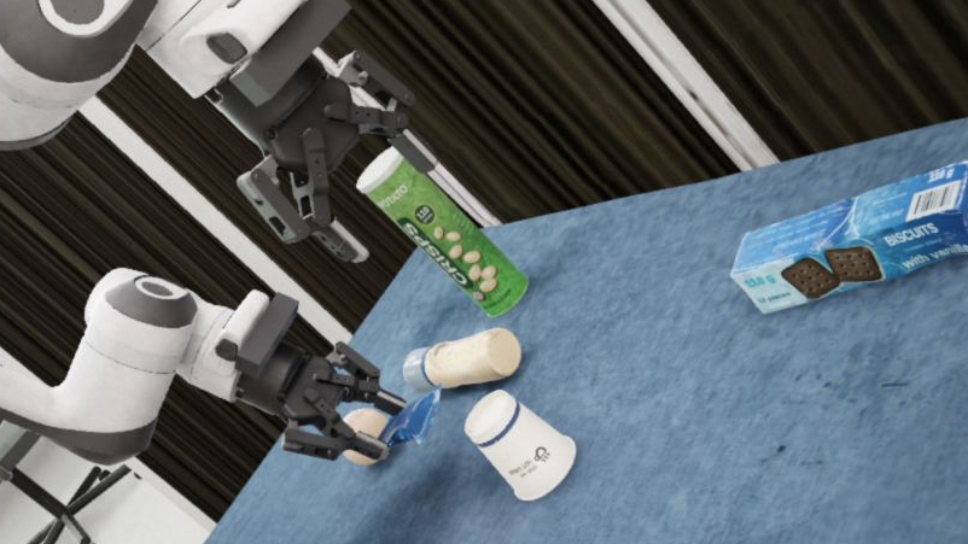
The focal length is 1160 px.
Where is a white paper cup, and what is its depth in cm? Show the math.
Pixel: (547, 462)
Edge pixels: (478, 401), (559, 483)
Apparent size = sqrt((559 - 478)**2 + (483 - 401)**2) = 115 px
True size ~ 10.7 cm
Distance = focal length * true size / apparent size = 1160 * 10.7 / 115 = 107.9 cm
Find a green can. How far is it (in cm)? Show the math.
Pixel: (452, 252)
Edge pixels: (388, 177), (516, 305)
Apparent size = sqrt((516 - 388)**2 + (305 - 177)**2) = 181 px
True size ~ 22.4 cm
Distance = focal length * true size / apparent size = 1160 * 22.4 / 181 = 143.6 cm
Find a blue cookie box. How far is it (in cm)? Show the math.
Pixel: (777, 278)
Edge pixels: (856, 196), (879, 282)
Apparent size = sqrt((879 - 856)**2 + (282 - 196)**2) = 89 px
True size ~ 7.3 cm
Distance = focal length * true size / apparent size = 1160 * 7.3 / 89 = 95.1 cm
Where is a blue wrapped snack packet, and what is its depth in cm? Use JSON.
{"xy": [418, 415], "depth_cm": 116.7}
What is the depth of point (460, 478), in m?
1.197
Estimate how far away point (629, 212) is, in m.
1.367
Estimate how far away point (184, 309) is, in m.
1.140
